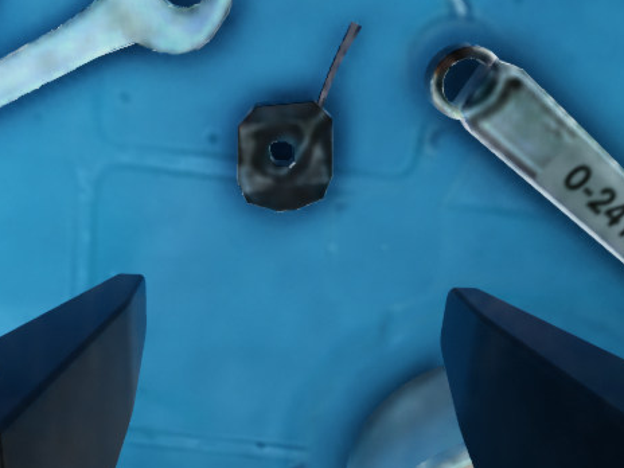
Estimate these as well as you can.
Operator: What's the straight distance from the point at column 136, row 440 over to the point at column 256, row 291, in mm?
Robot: 67 mm.
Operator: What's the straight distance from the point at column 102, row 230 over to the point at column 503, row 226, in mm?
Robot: 115 mm.
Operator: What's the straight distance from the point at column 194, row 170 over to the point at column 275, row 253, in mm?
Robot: 34 mm.
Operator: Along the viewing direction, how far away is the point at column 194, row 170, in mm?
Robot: 194 mm.
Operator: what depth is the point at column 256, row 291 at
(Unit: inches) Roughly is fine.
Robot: 8 in.
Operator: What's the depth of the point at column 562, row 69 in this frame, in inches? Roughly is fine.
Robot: 8 in.
